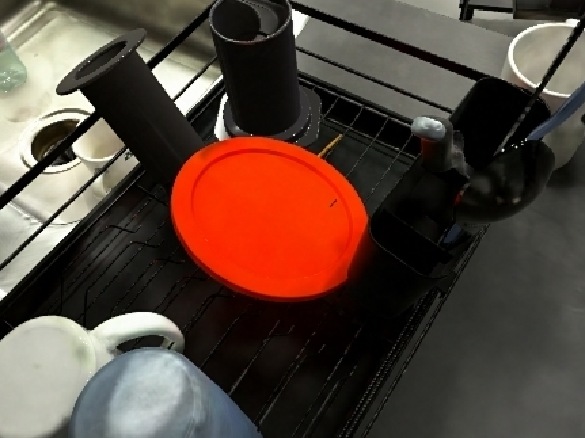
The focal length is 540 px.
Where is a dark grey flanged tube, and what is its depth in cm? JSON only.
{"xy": [170, 140], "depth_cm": 43.0}
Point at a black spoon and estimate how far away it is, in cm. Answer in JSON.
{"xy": [524, 168], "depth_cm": 23.3}
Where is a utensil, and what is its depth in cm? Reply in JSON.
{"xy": [436, 130], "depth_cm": 30.2}
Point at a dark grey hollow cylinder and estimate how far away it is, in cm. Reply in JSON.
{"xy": [254, 109], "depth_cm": 45.1}
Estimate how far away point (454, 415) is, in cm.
40.5
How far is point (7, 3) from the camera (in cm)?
89.5
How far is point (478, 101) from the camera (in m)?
0.393
